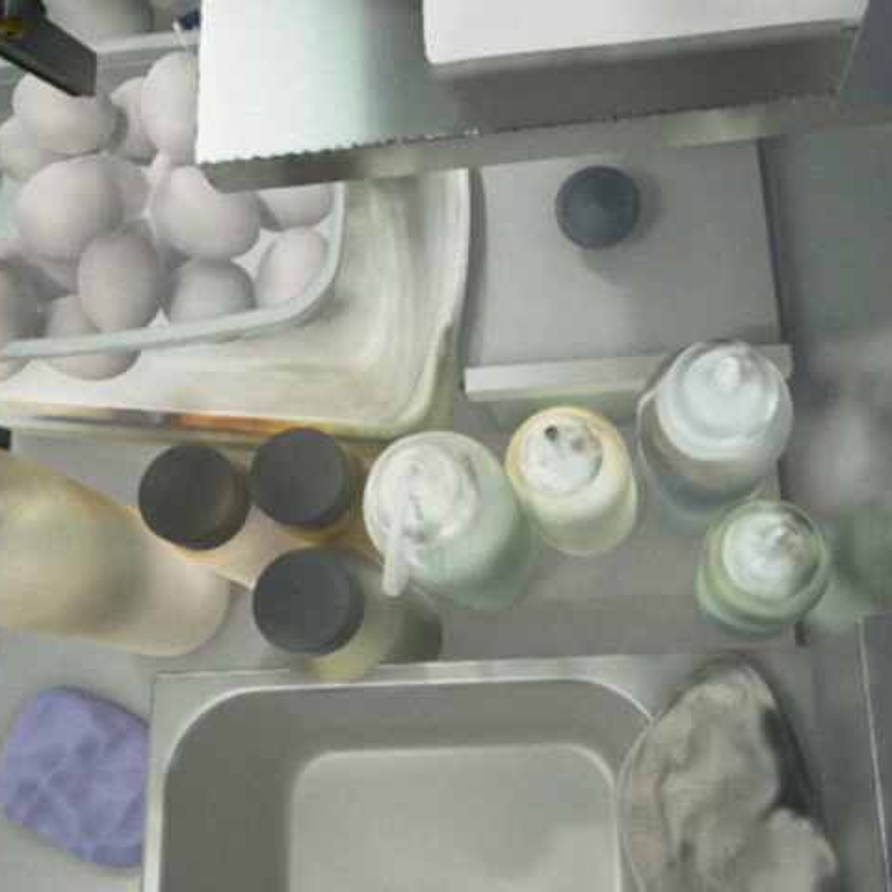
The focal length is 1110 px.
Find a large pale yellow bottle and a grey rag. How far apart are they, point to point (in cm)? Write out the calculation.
Large pale yellow bottle: at (58, 575), depth ≈ 48.9 cm
Grey rag: at (727, 833), depth ≈ 46.0 cm
Difference across the image ≈ 30.8 cm
Depth difference = 48.9 - 46.0 = 2.9 cm
Distance = sqrt(difference across the image^2 + depth difference^2) = sqrt(30.8^2 + 2.9^2) = 30.9 cm
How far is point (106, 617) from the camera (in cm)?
55.0
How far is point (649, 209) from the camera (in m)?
0.604
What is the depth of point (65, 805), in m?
0.631
